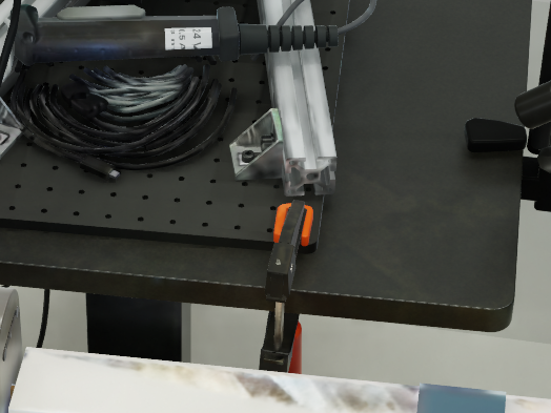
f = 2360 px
So how far is point (122,133) from the grey cable at (287,13)? Reply in plain English.
About 0.18 metres.

Guess how far the enabling switch at (203,32) is from the lens. Reply in plain English.
Depth: 1.89 metres.

How far away does the grey cable at (287,13) sit from the point where this was shot? Reply in plain English.
It's about 1.94 metres away.

Point (416,328) vs the black cable coil at (160,93): how much deeper into the scene is the first? Reply in plain English.
Roughly 0.88 metres farther from the camera.

Which one is less deep in the scene, point (235,312) or point (236,297)? Reply in plain English.
It looks like point (236,297) is nearer.

In the actual world, point (235,312) is how far from the black cable coil at (160,93)? Reply in plain English.
Around 0.91 metres, point to point.

